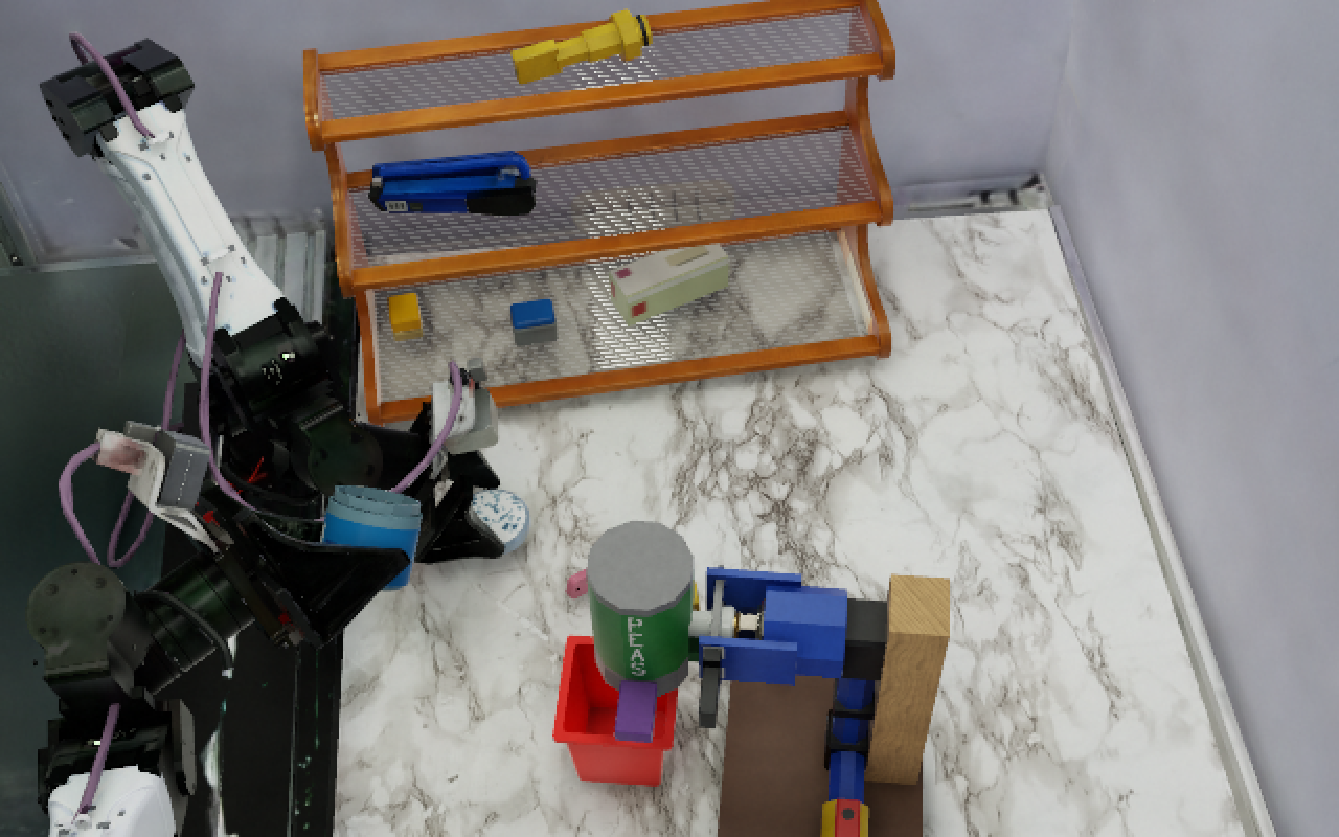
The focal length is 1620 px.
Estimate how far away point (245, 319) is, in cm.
123.6
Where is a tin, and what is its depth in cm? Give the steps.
Position in the image: (626, 603)
Edges: (589, 608), (692, 608)
Span in pixels = 692 - 589 = 103 px
Actual span ~ 6.9 cm
Depth = focal length * actual span / span in pixels = 1620 * 6.9 / 103 = 108.5 cm
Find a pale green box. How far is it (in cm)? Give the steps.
Position in the image: (693, 275)
Edges: (613, 301), (728, 255)
Span in pixels = sqrt((728 - 613)**2 + (301 - 255)**2) = 124 px
Actual span ~ 11.8 cm
Depth = focal length * actual span / span in pixels = 1620 * 11.8 / 124 = 154.2 cm
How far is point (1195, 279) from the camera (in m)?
1.29
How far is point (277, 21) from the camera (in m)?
1.46
